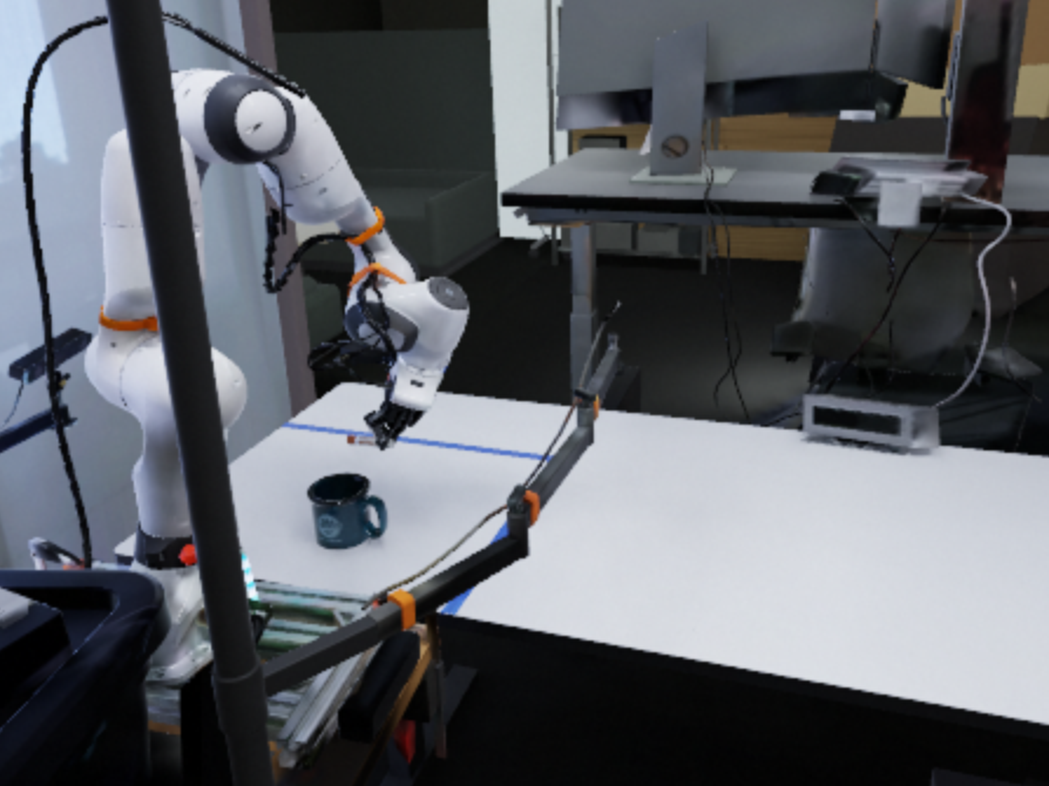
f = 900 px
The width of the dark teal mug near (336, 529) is 12 cm.
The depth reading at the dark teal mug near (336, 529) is 148 cm.
